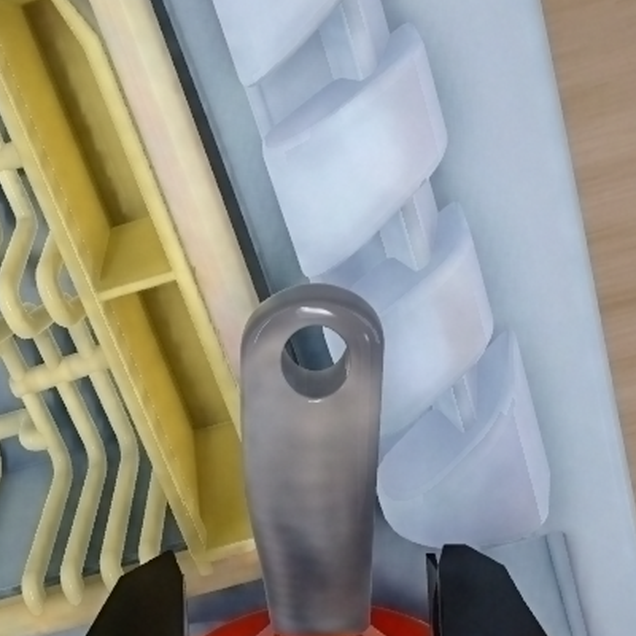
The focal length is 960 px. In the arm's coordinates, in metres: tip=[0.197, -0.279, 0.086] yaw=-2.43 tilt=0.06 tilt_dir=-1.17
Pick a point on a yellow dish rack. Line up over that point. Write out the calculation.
Yellow dish rack: at (48, 35)
Going straight down, the gripper lands at: (303, 576)
Gap right in the image ~ -0.049 m
Gap up in the image ~ 0.075 m
Image right, in the arm's axes = (cos(yaw), sin(yaw)) = (cos(-2.43), sin(-2.43)) = (-0.757, -0.653)
Image up, in the arm's axes = (-sin(yaw), cos(yaw)) = (0.653, -0.757)
Move = gap right * image right + gap up * image up = -0.049 * (-0.757, -0.653) + 0.075 * (0.653, -0.757) = (0.086, -0.025) m
Target = tip + move = (0.197, -0.279) + (0.086, -0.025) = (0.283, -0.304) m
Length of the move = sqrt(0.086**2 + (-0.025)**2) = 0.090 m
Lined up before moving (within 0.02 m)? 0.090 >= 0.02, so no
